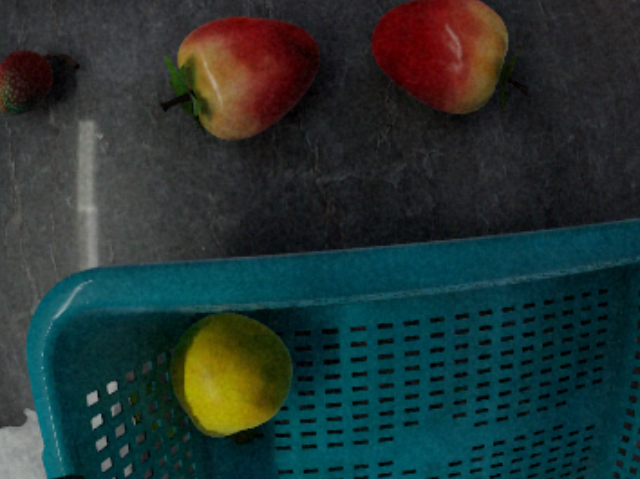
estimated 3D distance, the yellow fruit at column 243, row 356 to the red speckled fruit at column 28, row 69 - 19.7 centimetres
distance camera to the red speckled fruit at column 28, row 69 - 18.8 centimetres
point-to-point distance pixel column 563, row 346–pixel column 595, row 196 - 9.9 centimetres
